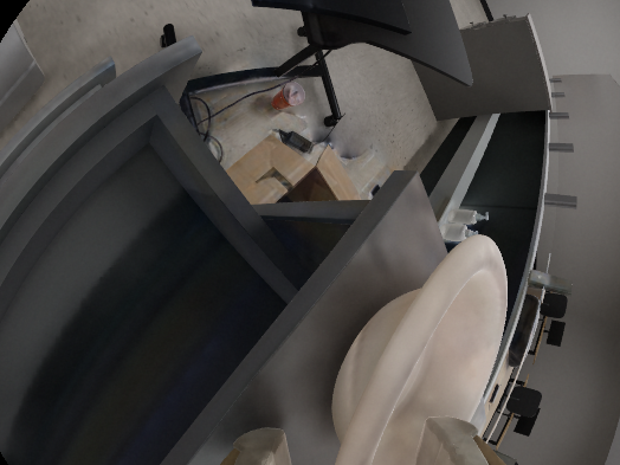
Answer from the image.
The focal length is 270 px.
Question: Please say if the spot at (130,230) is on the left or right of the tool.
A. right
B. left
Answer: B

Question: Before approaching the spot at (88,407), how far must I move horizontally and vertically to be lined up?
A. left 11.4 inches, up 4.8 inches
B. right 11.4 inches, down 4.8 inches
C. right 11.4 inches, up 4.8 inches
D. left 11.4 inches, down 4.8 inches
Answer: D

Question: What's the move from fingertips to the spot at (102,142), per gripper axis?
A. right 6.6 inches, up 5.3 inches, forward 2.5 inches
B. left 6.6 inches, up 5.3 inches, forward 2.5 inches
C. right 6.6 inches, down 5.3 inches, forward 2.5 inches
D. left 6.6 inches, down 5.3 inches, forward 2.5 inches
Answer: B

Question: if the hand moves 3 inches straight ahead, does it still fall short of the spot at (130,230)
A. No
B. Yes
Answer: B

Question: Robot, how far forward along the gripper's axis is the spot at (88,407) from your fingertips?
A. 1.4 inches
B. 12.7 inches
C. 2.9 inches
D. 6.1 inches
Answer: C

